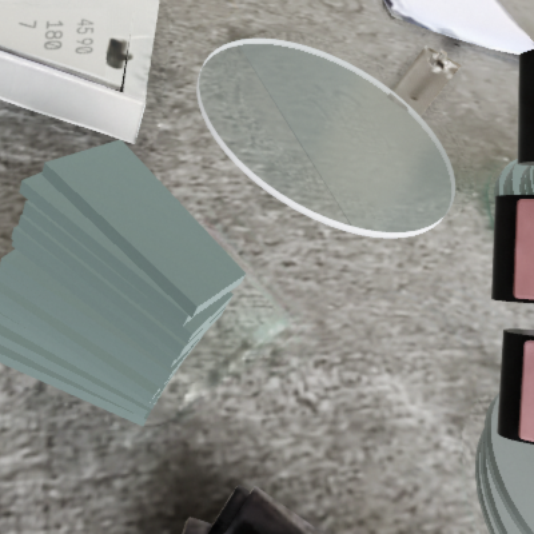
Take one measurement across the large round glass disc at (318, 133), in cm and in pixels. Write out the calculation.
Real size ≈ 16.8 cm
Opposite edges: (202, 64), (448, 211)
Size in the image = √((448 - 202)² + (211 - 64)²) = 287 px
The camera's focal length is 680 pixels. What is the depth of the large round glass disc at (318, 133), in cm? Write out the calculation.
Depth = focal length × real size / size in the image = 680 × 16.8 / 287 = 39.8 cm
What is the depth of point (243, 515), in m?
0.204
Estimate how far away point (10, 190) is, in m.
0.281
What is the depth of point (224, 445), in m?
0.247
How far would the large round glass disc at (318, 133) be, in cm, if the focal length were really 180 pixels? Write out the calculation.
Depth = focal length × real size / size in the image = 180 × 16.8 / 287 = 10.5 cm
